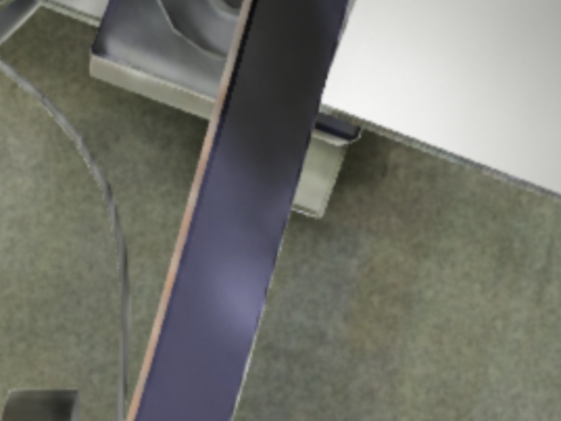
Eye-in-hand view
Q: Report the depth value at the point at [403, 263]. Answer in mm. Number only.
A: 1396
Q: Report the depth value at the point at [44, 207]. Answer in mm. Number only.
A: 1343
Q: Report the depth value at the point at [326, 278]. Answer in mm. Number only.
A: 1384
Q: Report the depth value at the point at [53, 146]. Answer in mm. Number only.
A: 1344
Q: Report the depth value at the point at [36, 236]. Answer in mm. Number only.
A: 1342
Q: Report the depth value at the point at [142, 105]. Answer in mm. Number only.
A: 1357
